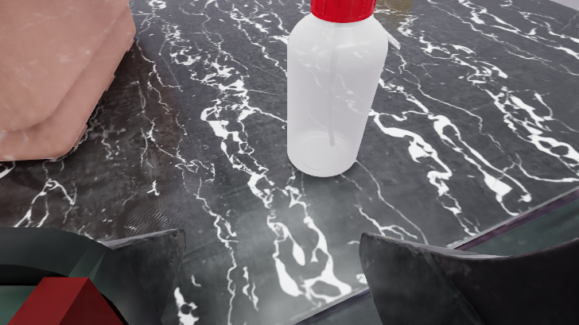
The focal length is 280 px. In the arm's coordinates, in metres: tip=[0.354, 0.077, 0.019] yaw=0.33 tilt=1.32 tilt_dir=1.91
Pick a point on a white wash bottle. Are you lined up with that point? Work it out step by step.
White wash bottle: at (320, 60)
Where the gripper would land if lowered vertically: (274, 269)
Gap right in the picture ~ 0.029 m
Gap up in the picture ~ 0.078 m
Picture right, in the arm's axes = (cos(yaw), sin(yaw)) = (cos(0.33), sin(0.33)) = (0.946, 0.324)
Picture up, in the arm's axes = (-sin(yaw), cos(yaw)) = (-0.324, 0.946)
Move = gap right * picture right + gap up * picture up = 0.029 * (0.946, 0.324) + 0.078 * (-0.324, 0.946) = (0.002, 0.083) m
New position = tip + move = (0.354, 0.077) + (0.002, 0.083) = (0.356, 0.160) m
Distance to move = sqrt(0.002**2 + 0.083**2) = 0.083 m
Lined up (within 0.02 m)? 0.083 >= 0.02, so no
